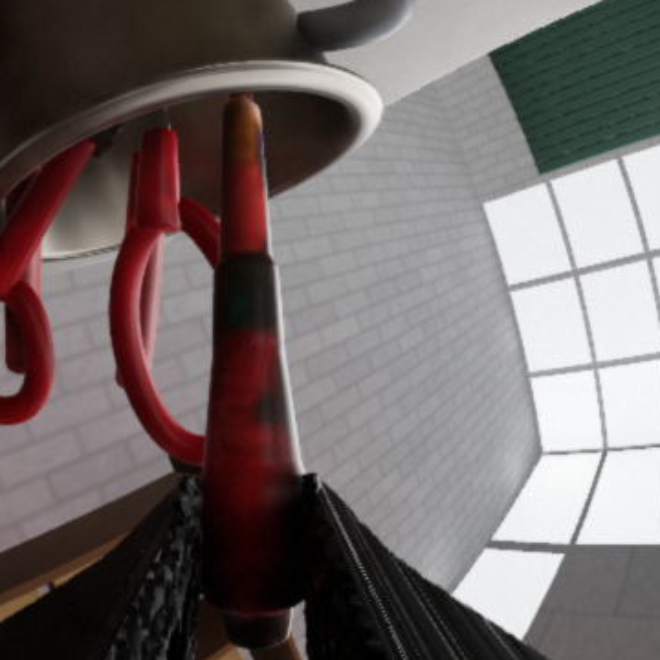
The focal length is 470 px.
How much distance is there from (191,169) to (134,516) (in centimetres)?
96.0

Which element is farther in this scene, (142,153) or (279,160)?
(279,160)

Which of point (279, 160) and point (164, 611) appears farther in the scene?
point (279, 160)

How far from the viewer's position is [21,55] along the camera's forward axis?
85 mm

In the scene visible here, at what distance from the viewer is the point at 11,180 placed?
8.5cm

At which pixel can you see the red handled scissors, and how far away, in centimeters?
(24, 220), 11.1 centimeters

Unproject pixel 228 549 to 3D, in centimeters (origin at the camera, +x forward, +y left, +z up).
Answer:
(8.1, 1.8, -4.1)

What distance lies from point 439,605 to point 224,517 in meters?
0.048

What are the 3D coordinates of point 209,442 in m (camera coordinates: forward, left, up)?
(0.089, 0.023, -0.022)

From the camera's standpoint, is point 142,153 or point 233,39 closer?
point 233,39

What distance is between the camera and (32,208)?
111mm

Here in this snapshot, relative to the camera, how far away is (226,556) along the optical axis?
0.264 feet

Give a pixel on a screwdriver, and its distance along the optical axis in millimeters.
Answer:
[255, 426], 87 millimeters

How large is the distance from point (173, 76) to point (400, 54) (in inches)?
16.52

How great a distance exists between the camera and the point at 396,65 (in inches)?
17.39

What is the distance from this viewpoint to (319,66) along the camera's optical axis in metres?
0.096

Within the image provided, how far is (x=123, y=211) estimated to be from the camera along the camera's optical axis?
0.192 m

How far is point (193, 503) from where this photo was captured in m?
0.077

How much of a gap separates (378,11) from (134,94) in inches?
2.77
